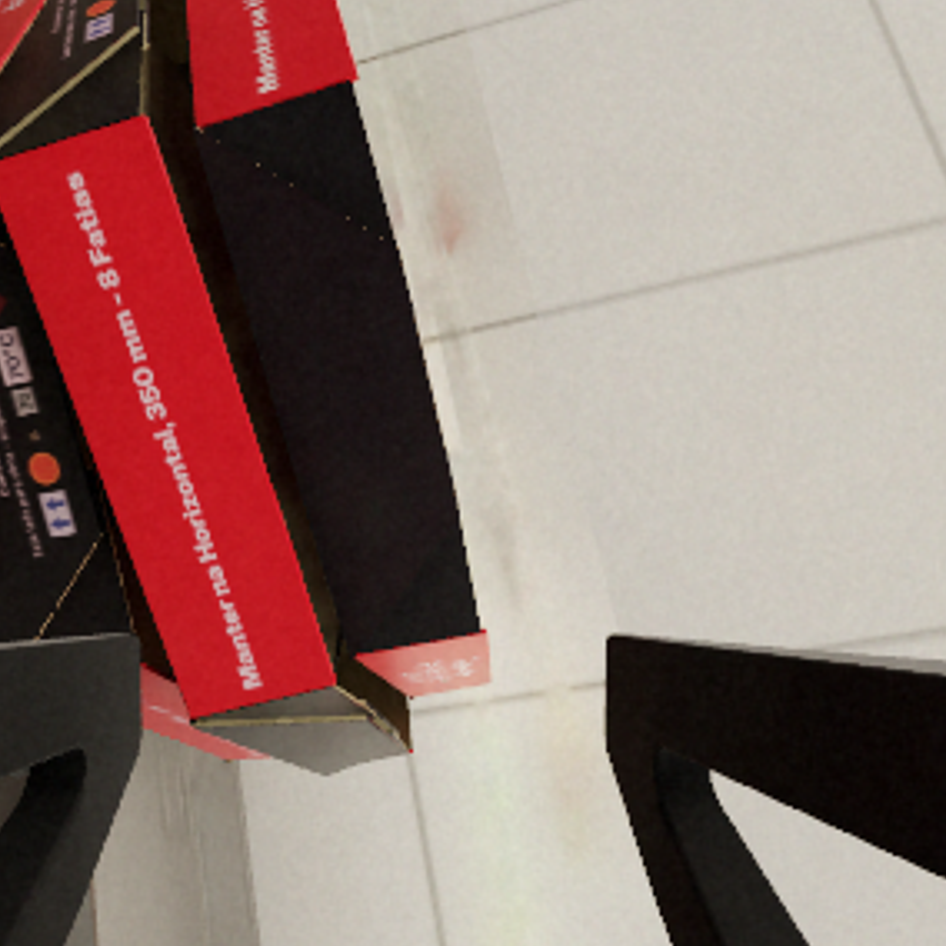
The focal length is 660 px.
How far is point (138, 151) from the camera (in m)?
0.147
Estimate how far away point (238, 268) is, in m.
0.156
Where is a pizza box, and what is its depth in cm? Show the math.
Position in the image: (284, 8)
Endpoints: (240, 286), (399, 248)
Apparent size = √((399 − 240)² + (286 − 248)²) = 163 px
True size ≈ 3.9 cm
Distance from the camera = focal length × true size / apparent size = 660 × 3.9 / 163 = 15.8 cm
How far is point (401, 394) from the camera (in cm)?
16.4
